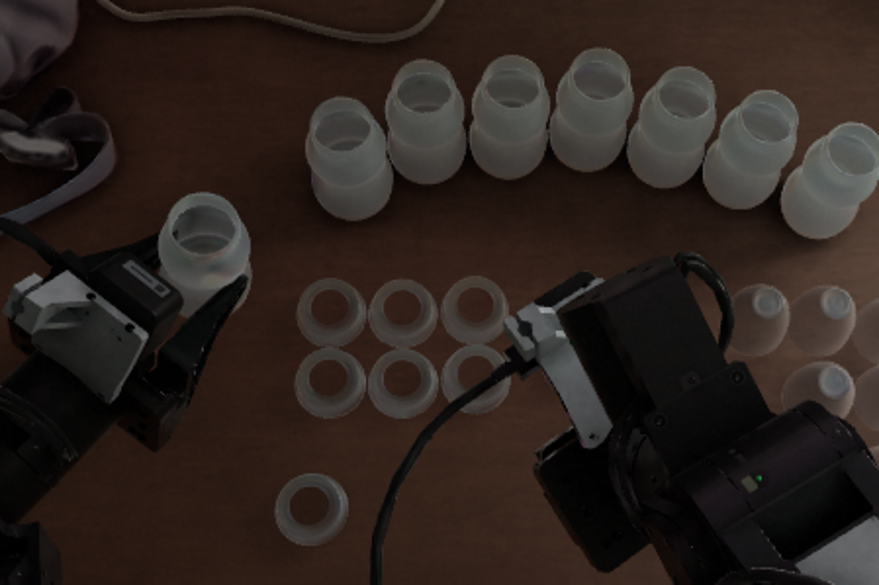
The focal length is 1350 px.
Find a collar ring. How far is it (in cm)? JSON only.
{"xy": [431, 380], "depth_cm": 85.3}
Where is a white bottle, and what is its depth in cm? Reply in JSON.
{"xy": [688, 114], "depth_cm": 91.2}
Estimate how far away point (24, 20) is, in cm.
84.3
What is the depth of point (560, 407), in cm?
87.6
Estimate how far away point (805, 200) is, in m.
0.889
